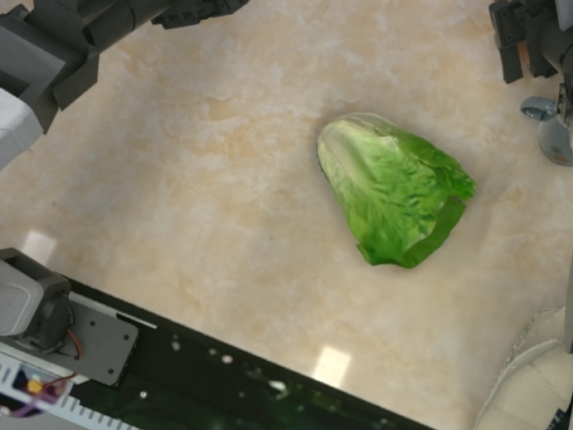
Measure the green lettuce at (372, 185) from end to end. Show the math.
Physical size ~ 17.8 cm
Endpoints: (316, 148), (449, 235)
Size in pixels = sqrt((449 - 316)**2 + (235 - 148)**2) = 159 px
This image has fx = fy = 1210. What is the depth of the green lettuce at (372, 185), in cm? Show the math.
Depth = focal length * physical size / size in pixels = 1210 * 17.8 / 159 = 135.5 cm
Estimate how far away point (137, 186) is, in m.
1.372
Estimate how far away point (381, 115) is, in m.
1.396
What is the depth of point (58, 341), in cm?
129.9
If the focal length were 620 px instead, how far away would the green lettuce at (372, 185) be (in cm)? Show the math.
Depth = focal length * physical size / size in pixels = 620 * 17.8 / 159 = 69.4 cm
